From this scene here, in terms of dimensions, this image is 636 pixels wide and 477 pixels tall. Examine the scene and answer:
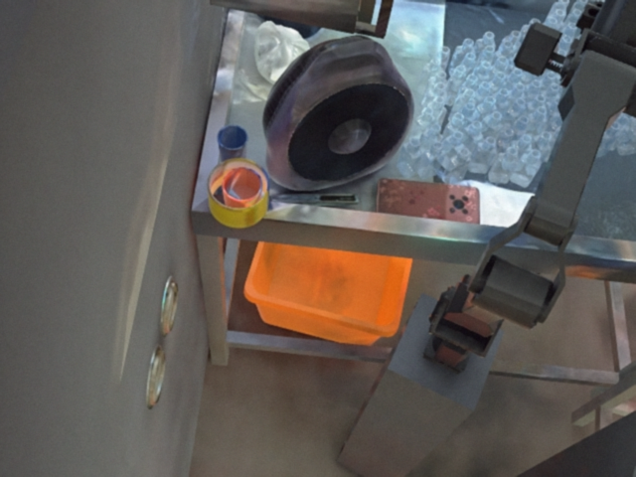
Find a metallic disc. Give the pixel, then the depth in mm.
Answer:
[154, 397], 954 mm

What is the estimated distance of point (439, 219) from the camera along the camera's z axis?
1.199m

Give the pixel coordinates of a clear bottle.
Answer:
[483, 154]

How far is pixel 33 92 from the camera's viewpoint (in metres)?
0.431

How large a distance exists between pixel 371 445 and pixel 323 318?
0.317 metres

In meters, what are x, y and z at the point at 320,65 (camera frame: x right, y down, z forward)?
(0.003, -0.240, 1.014)

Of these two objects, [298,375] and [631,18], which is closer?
[631,18]

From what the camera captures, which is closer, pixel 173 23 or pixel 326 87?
pixel 173 23

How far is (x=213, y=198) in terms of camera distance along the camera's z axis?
1.082 meters

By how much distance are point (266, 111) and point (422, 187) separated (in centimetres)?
29.9

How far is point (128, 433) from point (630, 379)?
1123mm

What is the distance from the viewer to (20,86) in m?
0.410

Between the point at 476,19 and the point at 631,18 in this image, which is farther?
the point at 476,19

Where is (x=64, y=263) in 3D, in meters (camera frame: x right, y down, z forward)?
(-0.183, 0.018, 0.528)

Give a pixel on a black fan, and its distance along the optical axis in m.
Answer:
[366,95], 1.068 m

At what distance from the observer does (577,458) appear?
131.1 cm

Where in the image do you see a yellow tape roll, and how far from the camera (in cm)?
(238, 209), 107.7 cm

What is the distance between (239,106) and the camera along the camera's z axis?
128.8 centimetres

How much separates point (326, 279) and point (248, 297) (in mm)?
319

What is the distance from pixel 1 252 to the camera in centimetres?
41.0

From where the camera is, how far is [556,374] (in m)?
1.701
